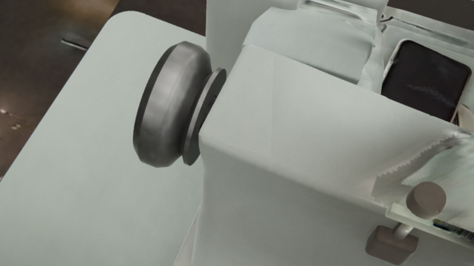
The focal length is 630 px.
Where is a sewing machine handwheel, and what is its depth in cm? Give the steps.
Location: (168, 113)
Opposite edges: (156, 167), (199, 45)
Size in pixels = sqrt((199 - 156)^2 + (167 - 45)^2) = 129 px
True size ≈ 8.3 cm
Depth = focal length * true size / size in pixels = 630 * 8.3 / 129 = 40.5 cm
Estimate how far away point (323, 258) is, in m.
0.419
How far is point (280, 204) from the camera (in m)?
0.391
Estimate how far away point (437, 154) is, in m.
0.363
